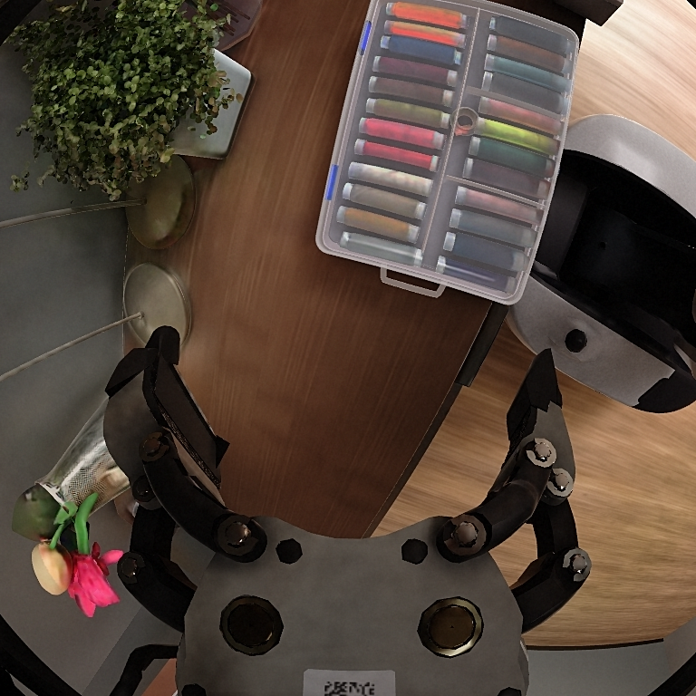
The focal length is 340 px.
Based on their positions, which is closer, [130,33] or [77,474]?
[130,33]

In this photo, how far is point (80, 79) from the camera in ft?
0.38

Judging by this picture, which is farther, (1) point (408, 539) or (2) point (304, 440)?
(2) point (304, 440)

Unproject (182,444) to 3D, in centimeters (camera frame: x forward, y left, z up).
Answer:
(9.0, 4.8, -2.8)

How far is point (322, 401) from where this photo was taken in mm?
359

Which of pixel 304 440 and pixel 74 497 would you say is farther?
pixel 304 440

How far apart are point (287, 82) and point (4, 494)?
543mm

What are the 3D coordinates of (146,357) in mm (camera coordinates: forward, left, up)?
(89, 59, -3)

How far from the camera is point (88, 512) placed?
241mm

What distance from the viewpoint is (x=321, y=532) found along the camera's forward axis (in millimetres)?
448

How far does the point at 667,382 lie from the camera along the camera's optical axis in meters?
0.55

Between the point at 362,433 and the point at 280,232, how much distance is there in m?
0.22

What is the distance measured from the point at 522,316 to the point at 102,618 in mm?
1153

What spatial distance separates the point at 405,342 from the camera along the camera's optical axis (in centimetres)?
31.3

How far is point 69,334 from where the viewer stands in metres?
0.31

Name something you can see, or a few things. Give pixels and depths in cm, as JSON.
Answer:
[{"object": "green potted plant", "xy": [133, 92], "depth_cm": 13.5}, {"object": "clear thread spool box", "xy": [442, 81], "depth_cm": 18.0}]

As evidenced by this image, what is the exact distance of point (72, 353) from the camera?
325mm

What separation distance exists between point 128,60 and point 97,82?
0.082ft
